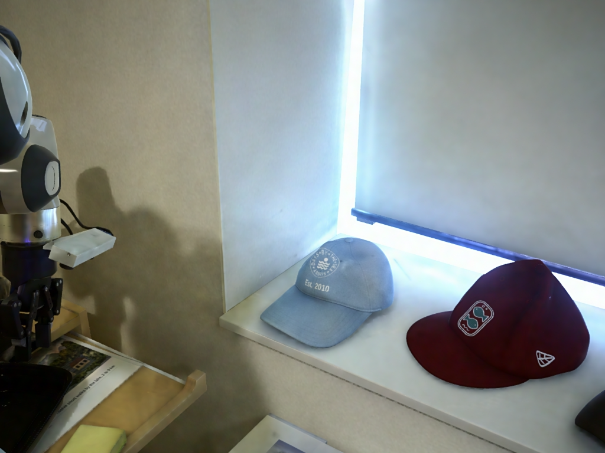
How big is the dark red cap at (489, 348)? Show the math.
Physical span ≈ 22.8 cm
Endpoints: (444, 381), (569, 293)
Span in pixels = sqrt((569 - 444)^2 + (381 - 293)^2) = 153 px
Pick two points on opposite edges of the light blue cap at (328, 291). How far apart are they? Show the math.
Physical span ≈ 13.9 cm
Endpoints: (302, 265), (361, 324)
Span in pixels = sqrt((361 - 302)^2 + (324 - 265)^2) = 83 px
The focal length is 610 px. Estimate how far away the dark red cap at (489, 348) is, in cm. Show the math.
Depth = focal length * physical span / span in pixels = 610 * 22.8 / 153 = 90.9 cm
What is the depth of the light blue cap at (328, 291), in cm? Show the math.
Depth = focal length * physical span / span in pixels = 610 * 13.9 / 83 = 102.2 cm
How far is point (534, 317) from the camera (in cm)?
85.8
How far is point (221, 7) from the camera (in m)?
0.82
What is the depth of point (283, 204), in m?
1.07
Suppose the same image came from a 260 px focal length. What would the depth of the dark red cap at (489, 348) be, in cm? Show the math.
Depth = focal length * physical span / span in pixels = 260 * 22.8 / 153 = 38.7 cm
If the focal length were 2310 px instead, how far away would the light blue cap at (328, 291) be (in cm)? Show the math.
Depth = focal length * physical span / span in pixels = 2310 * 13.9 / 83 = 386.9 cm
